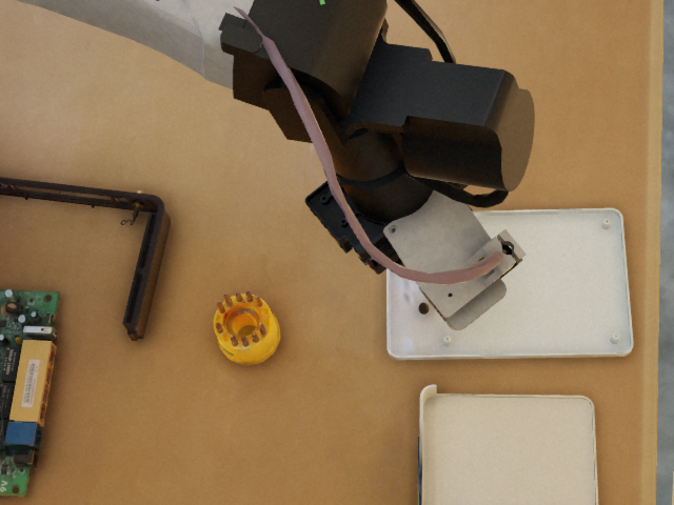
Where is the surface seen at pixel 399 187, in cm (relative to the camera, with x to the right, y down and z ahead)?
(3.7, -3.9, 78.0)

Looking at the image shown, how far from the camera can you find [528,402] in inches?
35.24

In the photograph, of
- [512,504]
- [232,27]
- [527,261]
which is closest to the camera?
[232,27]

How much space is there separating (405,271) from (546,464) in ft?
0.82

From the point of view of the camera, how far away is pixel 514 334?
915 millimetres

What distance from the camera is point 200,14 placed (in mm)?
663

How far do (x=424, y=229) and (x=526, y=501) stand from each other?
0.21m

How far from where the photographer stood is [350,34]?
672mm

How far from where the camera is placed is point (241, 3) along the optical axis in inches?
26.25

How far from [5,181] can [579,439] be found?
45.5cm

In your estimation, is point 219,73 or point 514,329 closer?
point 219,73

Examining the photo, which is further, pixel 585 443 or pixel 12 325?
pixel 12 325

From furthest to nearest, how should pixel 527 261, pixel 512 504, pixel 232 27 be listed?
pixel 527 261 > pixel 512 504 > pixel 232 27

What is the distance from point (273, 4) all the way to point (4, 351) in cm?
39.2

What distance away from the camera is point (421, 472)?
85.8 cm

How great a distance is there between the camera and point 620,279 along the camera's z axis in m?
0.93

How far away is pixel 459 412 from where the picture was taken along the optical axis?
2.939 ft

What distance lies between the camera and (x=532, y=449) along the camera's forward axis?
0.88 meters

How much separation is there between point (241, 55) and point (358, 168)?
0.12 m

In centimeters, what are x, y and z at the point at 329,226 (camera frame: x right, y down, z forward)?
(-0.5, -1.6, 83.0)

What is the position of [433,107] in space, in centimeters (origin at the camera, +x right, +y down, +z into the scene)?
(5.1, -7.7, 69.2)

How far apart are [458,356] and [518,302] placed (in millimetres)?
60

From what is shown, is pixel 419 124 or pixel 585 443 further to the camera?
pixel 585 443
